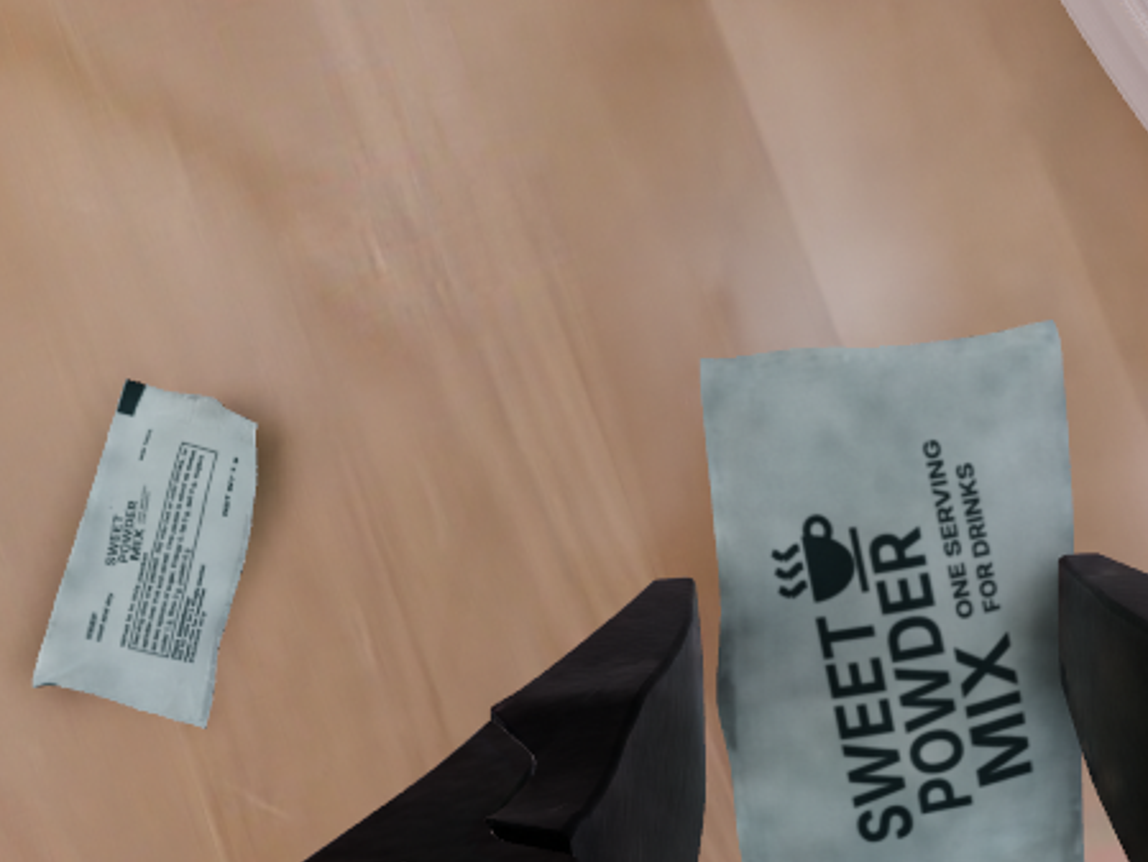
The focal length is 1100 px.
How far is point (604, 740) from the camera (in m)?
0.07
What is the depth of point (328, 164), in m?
0.21
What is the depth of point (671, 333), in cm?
20.6
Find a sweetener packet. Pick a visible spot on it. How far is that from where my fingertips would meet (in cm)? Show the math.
Where the fingertips would meet: pixel (889, 618), depth ≈ 10.8 cm
Sweetener packet: pixel (903, 727), depth ≈ 10.3 cm
Forward = object depth − fingertip depth = 10.3 − 10.8 = -0.5 cm
Right of the fingertips ≈ 0.1 cm
Down from the fingertips ≈ 0.9 cm
Total distance = √(forward² + right² + down²) = √((-0.5)² + 0.1² + 0.9²) = 1.0 cm
